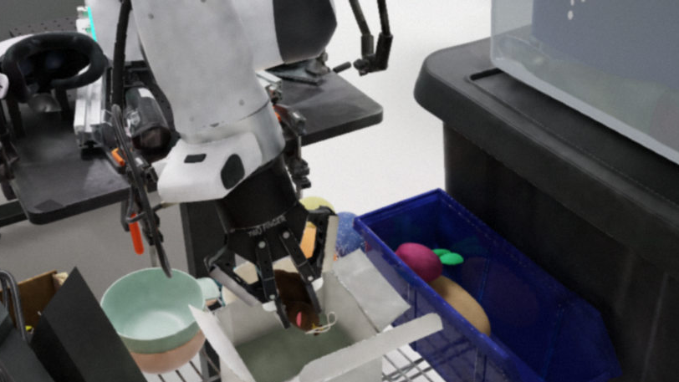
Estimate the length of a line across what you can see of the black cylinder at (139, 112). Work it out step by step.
True span ≈ 5.5 cm
Endpoints: (124, 116), (159, 108)
Span in pixels = √((159 − 124)² + (116 − 108)²) = 36 px
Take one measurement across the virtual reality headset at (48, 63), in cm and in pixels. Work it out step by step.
True span ≈ 9.1 cm
Endpoints: (40, 33), (56, 89)
Span in pixels = √((56 − 40)² + (89 − 33)²) = 58 px
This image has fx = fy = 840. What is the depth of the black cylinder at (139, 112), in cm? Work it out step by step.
Depth = focal length × true span ÷ span in pixels = 840 × 5.5 ÷ 36 = 128.3 cm
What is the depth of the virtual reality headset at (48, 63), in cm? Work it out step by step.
Depth = focal length × true span ÷ span in pixels = 840 × 9.1 ÷ 58 = 131.8 cm
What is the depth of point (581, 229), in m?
0.889
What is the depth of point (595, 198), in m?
0.803
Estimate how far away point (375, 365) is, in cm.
88.4
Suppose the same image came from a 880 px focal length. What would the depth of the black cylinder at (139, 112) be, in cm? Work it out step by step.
Depth = focal length × true span ÷ span in pixels = 880 × 5.5 ÷ 36 = 134.4 cm
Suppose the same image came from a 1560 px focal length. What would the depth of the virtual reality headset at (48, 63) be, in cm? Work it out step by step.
Depth = focal length × true span ÷ span in pixels = 1560 × 9.1 ÷ 58 = 244.8 cm
